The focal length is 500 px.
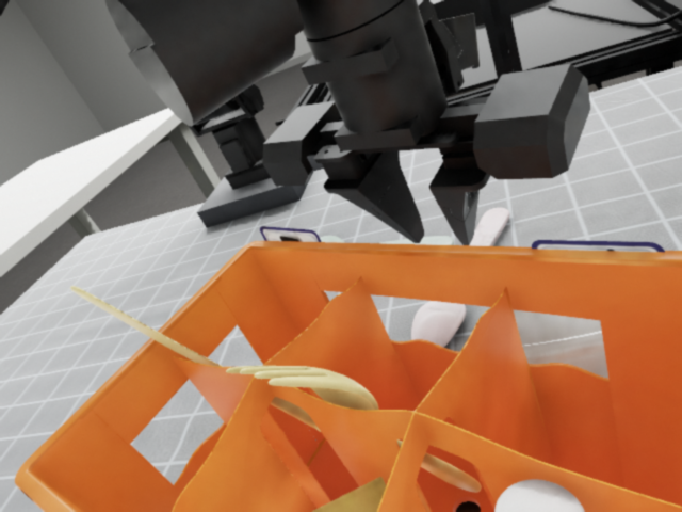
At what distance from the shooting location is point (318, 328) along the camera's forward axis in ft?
0.638

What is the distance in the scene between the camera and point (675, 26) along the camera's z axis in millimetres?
656

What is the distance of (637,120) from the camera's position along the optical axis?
1.480 feet

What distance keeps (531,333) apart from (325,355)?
126 mm

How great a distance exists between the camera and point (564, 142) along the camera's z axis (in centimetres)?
21.8

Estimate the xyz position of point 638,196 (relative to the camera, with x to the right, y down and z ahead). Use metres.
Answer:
(0.218, -0.043, 0.367)

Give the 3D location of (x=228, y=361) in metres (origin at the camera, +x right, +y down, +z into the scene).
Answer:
(-0.091, 0.085, 0.405)

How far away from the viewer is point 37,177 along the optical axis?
145.9 cm

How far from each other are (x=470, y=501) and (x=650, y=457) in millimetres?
85

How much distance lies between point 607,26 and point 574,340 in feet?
2.246

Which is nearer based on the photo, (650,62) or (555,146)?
(555,146)

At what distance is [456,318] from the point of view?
1.070 ft

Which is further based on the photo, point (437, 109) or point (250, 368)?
point (437, 109)

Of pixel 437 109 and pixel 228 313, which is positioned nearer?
pixel 228 313

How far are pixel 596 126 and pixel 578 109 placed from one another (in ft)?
0.904

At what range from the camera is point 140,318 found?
1.723 ft

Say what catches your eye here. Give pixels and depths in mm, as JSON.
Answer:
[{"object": "yellow fork", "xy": [341, 384], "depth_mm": 135}, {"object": "wire", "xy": [669, 19], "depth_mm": 640}]

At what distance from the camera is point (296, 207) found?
59.7 centimetres
